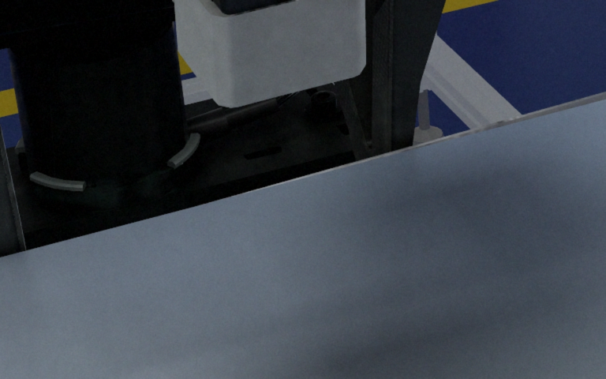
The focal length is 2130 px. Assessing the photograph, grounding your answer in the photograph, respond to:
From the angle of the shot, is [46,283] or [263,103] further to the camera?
[263,103]

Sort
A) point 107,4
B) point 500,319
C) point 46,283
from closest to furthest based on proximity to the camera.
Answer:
point 500,319 → point 46,283 → point 107,4

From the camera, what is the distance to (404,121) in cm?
52.4

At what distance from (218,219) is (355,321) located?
2.28 inches

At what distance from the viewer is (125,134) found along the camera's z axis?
0.777m

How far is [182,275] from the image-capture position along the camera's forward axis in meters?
0.480

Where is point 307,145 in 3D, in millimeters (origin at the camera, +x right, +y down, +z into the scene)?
(2, -17, 816)

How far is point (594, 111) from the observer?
0.532 m

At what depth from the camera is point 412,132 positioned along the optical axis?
20.73 inches

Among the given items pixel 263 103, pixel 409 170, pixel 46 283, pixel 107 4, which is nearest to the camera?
pixel 46 283

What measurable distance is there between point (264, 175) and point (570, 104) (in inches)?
10.81

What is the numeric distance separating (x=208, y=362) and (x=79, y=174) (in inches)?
13.54

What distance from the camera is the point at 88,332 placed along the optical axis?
1.519 feet

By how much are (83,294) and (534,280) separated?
101mm

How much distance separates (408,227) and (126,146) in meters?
0.304

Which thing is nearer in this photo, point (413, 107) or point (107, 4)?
point (413, 107)

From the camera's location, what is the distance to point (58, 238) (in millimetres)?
782

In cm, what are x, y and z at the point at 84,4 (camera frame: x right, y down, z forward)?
(-7.5, -6.4, 73.3)

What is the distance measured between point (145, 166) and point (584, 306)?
1.163 ft

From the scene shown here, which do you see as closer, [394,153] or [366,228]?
[366,228]

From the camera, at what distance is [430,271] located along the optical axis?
1.550ft

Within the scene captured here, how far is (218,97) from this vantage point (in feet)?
1.381

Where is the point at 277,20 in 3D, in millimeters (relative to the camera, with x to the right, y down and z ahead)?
(-5, -33, 414)
